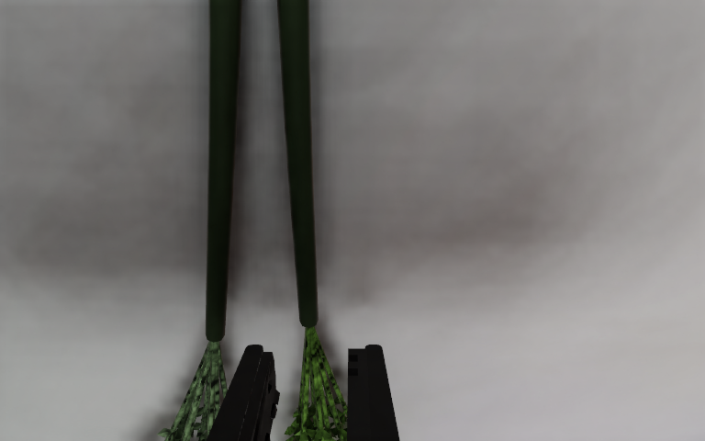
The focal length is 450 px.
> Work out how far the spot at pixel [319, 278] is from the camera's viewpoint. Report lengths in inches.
The spot at pixel [319, 278] sits about 4.5 in away.
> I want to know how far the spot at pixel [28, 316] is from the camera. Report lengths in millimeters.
The camera is 113 mm from the spot at pixel [28, 316].
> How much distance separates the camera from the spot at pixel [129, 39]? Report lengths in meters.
Depth: 0.071 m.
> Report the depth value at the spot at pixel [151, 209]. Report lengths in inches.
Close to 3.7 in.
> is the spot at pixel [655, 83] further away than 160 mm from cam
No
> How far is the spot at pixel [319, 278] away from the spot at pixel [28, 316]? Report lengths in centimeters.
Roughly 7.4 cm in a straight line.
